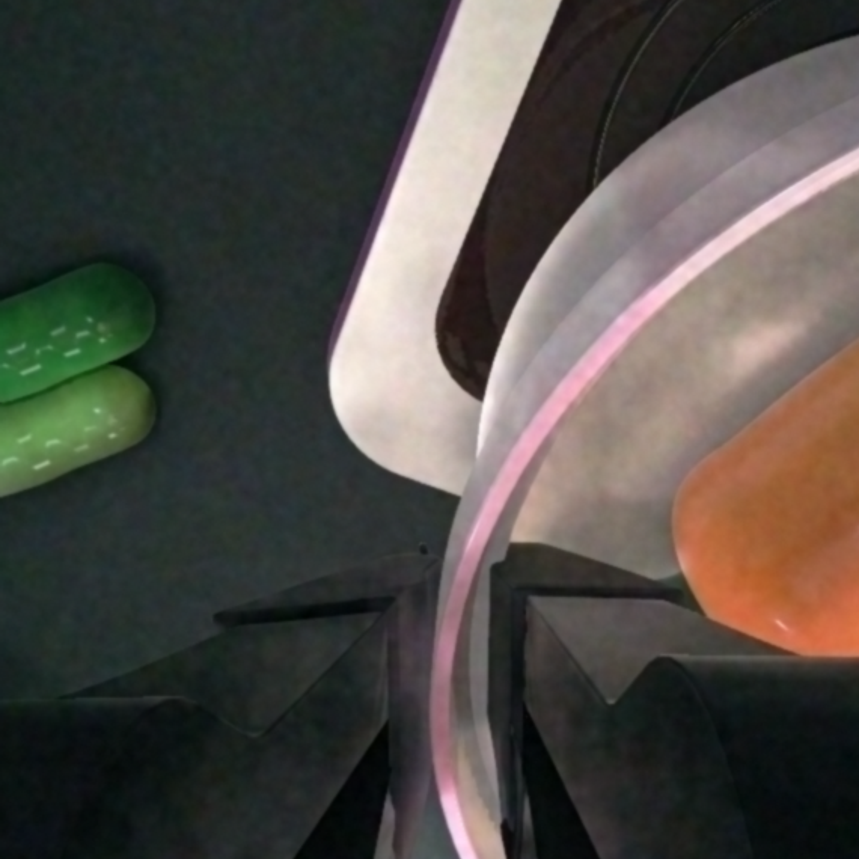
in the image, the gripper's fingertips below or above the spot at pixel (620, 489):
below
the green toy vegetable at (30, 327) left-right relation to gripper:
left
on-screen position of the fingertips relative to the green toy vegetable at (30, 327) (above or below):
below
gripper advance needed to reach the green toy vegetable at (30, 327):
0.10 meters
